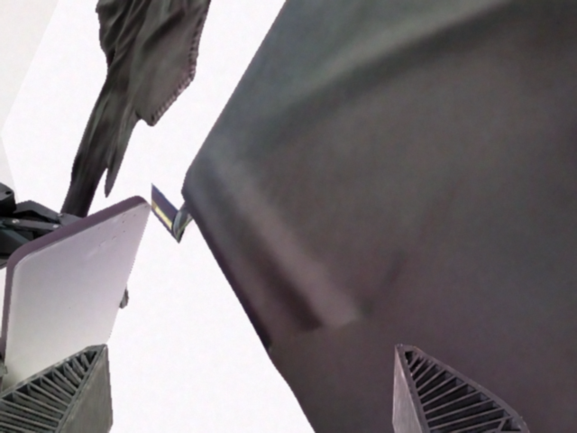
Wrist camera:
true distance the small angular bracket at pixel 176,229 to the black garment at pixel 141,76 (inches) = 11.4
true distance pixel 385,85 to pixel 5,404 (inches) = 11.6
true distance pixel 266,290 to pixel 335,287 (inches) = 2.5
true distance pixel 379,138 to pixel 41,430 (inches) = 10.7
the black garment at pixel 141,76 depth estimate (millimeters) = 786
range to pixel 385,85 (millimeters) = 401
